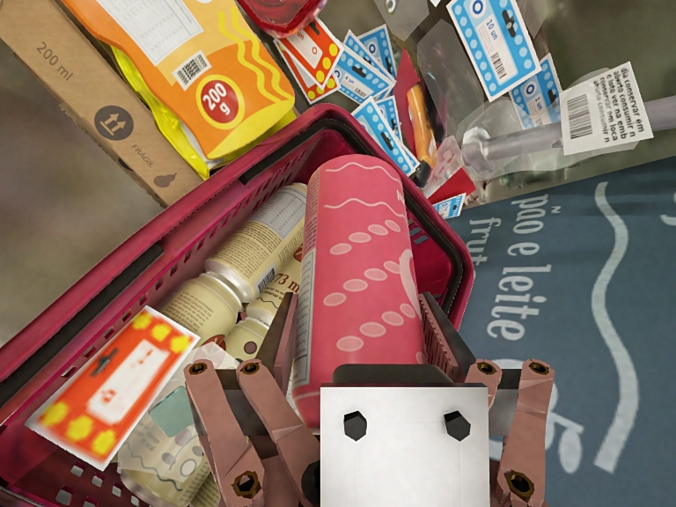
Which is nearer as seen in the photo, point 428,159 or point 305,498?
point 305,498

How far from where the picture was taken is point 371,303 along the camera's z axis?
0.466ft

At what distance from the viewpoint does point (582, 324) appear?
1.093 feet

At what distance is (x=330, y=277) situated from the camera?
153mm

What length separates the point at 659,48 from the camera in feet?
1.204

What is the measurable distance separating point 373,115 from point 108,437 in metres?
0.403

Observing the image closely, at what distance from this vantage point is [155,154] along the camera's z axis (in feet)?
0.972

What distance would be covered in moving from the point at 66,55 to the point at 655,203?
63.3 cm

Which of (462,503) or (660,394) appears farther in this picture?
(660,394)

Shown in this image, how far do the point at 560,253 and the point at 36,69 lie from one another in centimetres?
57.9

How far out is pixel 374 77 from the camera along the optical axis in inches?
15.43

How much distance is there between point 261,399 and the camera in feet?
0.325

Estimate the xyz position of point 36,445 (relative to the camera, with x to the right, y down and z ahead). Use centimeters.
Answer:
(-20.1, 12.9, 21.3)

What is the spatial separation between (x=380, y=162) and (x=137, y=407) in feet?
0.795

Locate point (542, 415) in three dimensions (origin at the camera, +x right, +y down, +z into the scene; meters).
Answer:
(0.060, 0.048, 0.094)

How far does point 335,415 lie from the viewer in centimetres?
5.1

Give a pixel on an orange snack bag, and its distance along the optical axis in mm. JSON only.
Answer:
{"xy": [182, 58], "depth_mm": 265}

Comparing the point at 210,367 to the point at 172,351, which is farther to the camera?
the point at 172,351
